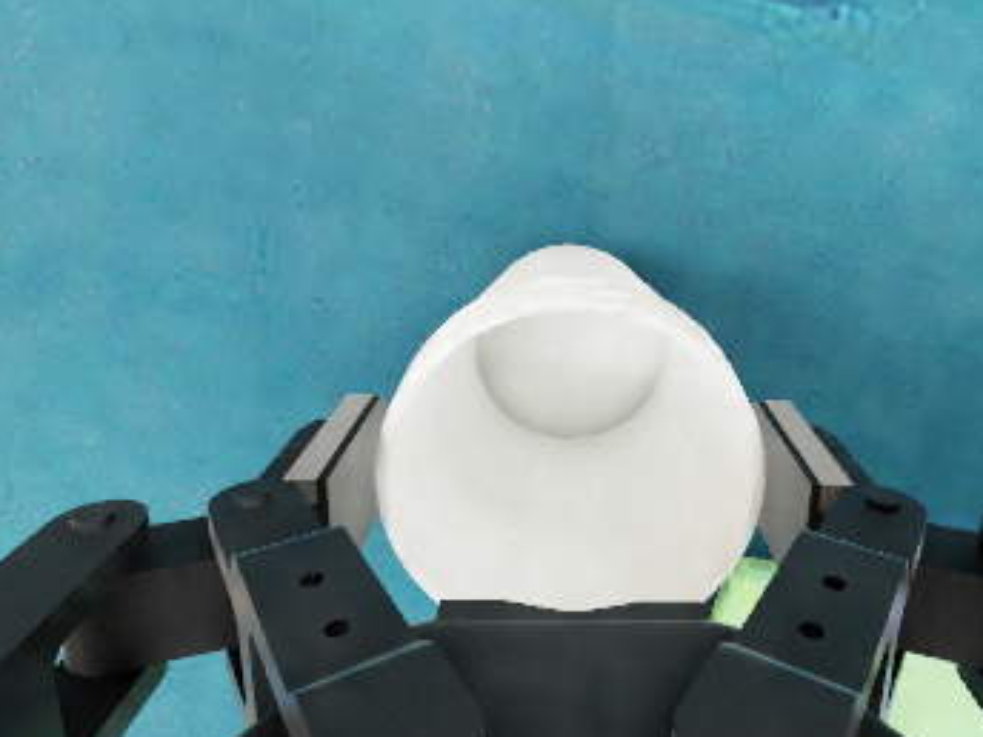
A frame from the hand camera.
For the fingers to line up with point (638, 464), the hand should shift two centimetres right.
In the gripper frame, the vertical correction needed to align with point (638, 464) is two centimetres down.
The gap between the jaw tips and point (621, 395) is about six centimetres.
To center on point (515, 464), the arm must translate left.
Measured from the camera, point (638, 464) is nineteen centimetres away.
